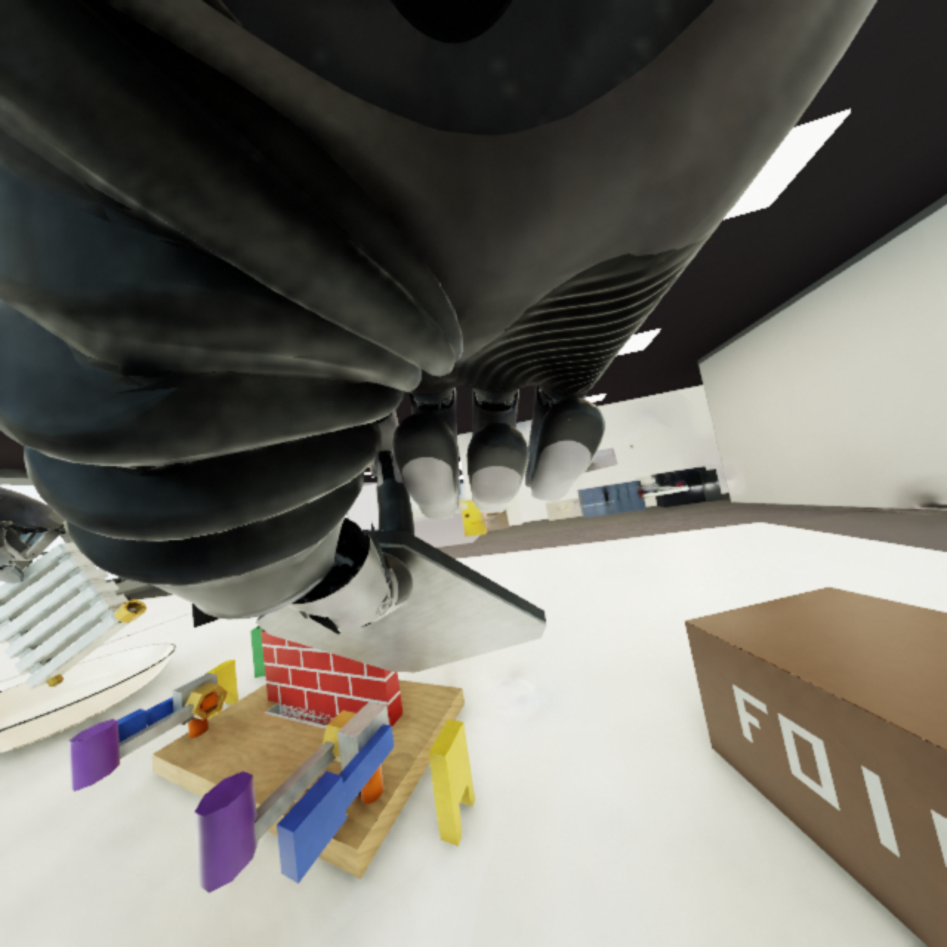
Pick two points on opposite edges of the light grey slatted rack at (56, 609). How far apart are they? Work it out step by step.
Real span ≈ 12.1 cm
Endpoints: (23, 569), (92, 652)
Span in the image = √((92 − 23)² + (652 − 569)²) = 108 px
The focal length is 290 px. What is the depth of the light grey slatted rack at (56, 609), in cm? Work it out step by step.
Depth = focal length × real span ÷ span in the image = 290 × 12.1 ÷ 108 = 32.5 cm
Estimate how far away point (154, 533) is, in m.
0.024
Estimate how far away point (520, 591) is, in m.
0.496
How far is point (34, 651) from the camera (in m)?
0.318
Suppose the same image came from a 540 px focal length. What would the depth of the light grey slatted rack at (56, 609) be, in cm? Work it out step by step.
Depth = focal length × real span ÷ span in the image = 540 × 12.1 ÷ 108 = 60.5 cm
